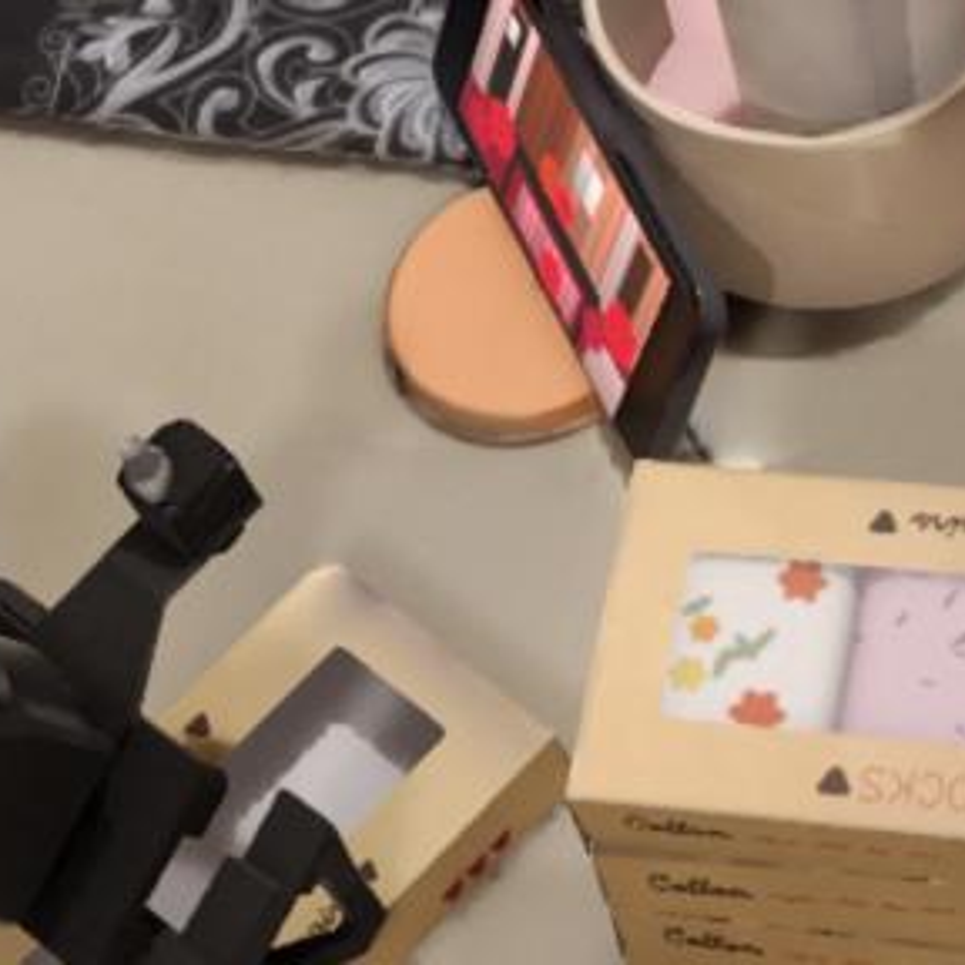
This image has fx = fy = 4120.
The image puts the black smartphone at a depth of 1.24 meters.
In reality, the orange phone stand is 0.05 meters wide.
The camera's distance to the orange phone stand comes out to 1.27 meters.
